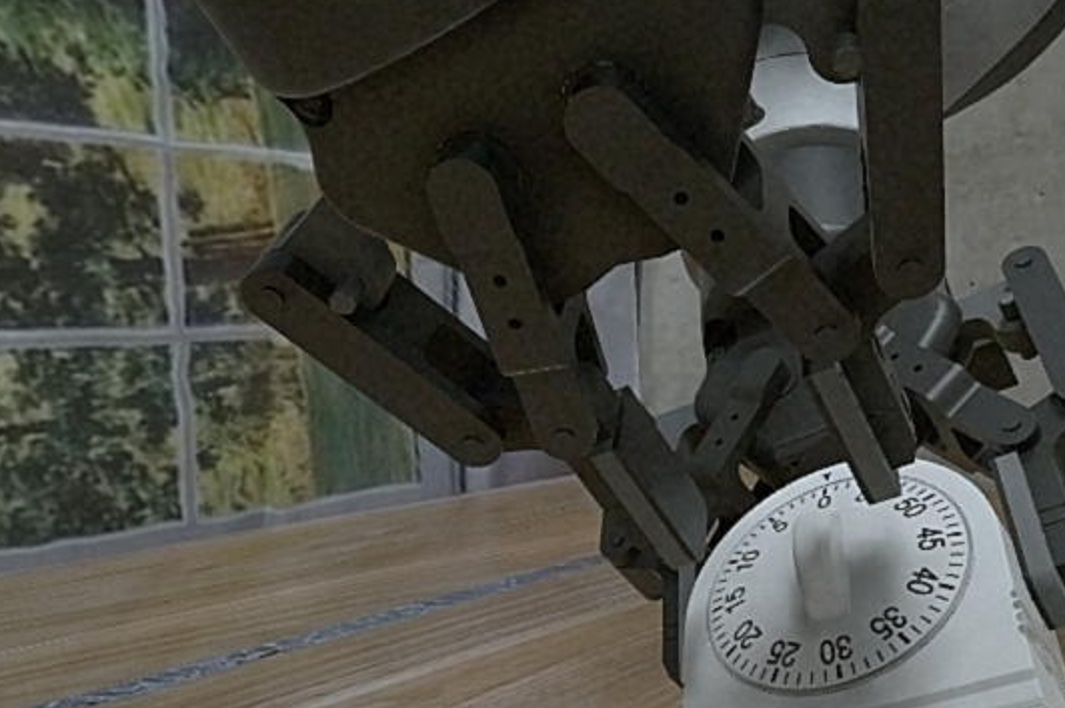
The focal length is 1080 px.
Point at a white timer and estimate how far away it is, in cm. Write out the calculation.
Position in the image: (867, 651)
Opposite edges: (680, 692), (1042, 619)
Size in pixels = √((1042 − 680)² + (692 − 619)²) = 369 px
True size ≈ 8.0 cm
Distance = focal length × true size ÷ size in pixels = 1080 × 8.0 ÷ 369 = 23.4 cm
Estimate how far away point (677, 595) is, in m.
0.289
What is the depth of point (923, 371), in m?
0.280
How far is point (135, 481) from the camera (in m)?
0.738
